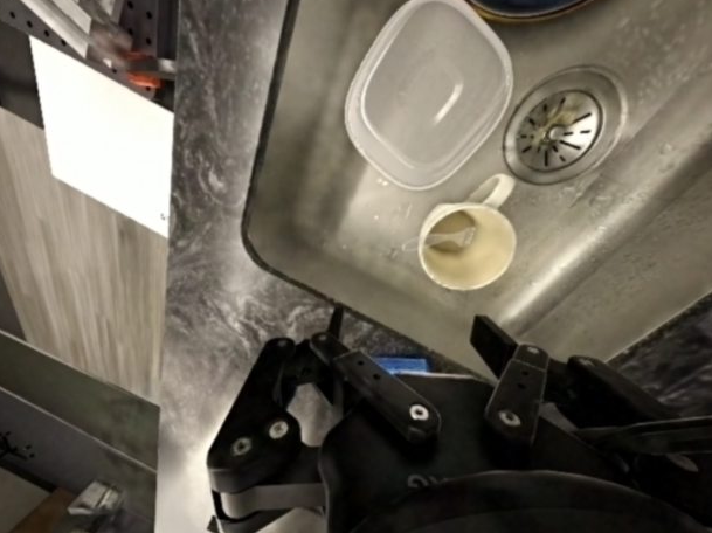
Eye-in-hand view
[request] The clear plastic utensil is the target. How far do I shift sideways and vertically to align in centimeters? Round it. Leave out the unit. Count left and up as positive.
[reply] (-3, +4)
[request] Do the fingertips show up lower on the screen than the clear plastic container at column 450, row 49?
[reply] yes
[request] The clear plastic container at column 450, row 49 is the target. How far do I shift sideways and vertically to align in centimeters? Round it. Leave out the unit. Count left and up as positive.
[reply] (-5, +22)
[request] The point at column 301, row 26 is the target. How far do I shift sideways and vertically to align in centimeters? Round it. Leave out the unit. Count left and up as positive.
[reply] (+9, +22)
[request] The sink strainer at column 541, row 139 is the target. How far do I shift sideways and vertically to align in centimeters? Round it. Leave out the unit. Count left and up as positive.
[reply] (-20, +16)
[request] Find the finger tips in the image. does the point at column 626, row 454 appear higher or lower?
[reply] lower
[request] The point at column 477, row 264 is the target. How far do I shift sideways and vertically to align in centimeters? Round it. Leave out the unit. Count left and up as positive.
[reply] (-11, +1)
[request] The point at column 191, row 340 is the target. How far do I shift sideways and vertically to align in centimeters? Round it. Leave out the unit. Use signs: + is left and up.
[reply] (+28, -11)
